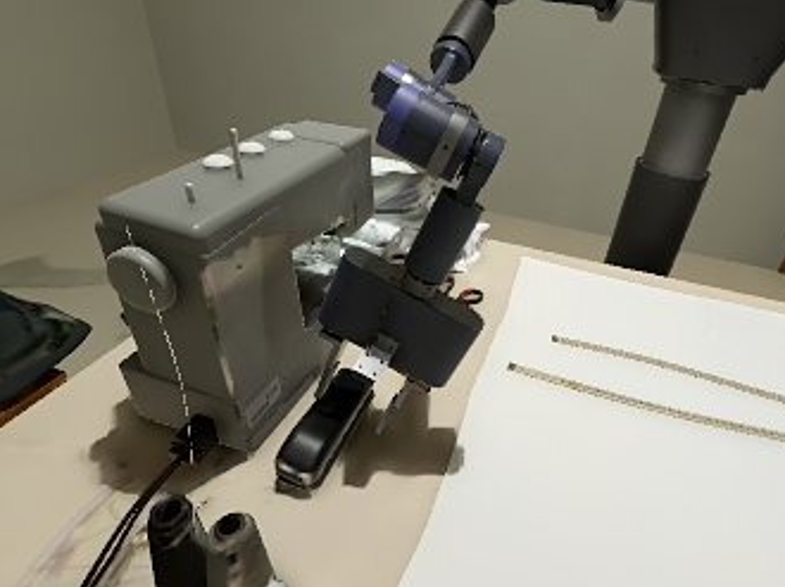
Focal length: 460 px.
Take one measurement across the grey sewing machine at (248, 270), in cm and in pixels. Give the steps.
True span ~ 32.6 cm
Endpoints: (226, 147), (276, 427)
Span in the image = sqrt((276 - 226)**2 + (427 - 147)**2) = 284 px
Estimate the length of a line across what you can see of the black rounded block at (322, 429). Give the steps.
True span ~ 6.3 cm
Endpoints: (302, 417), (347, 444)
Span in the image = sqrt((347 - 302)**2 + (444 - 417)**2) = 52 px
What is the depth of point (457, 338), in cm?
46.1
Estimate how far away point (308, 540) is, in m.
0.45
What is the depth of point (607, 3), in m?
0.87
